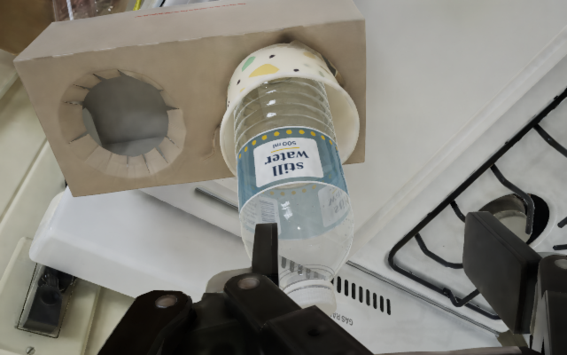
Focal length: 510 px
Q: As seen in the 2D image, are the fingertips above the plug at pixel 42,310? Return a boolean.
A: true
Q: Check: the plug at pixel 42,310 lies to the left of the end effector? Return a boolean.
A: true
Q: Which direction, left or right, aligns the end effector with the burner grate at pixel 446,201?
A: right
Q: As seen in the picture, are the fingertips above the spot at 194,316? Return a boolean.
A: true
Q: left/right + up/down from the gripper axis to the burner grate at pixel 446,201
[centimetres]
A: 16.5 cm right, 12.1 cm down
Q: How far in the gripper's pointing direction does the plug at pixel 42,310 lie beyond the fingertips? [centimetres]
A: 20.2 cm
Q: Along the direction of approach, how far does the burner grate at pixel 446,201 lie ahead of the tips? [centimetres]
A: 36.3 cm
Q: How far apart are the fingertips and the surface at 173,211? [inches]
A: 13.7 in
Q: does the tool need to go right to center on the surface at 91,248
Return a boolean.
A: false
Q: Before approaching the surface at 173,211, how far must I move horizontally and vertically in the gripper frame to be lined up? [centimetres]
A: 12.4 cm left, 10.7 cm down
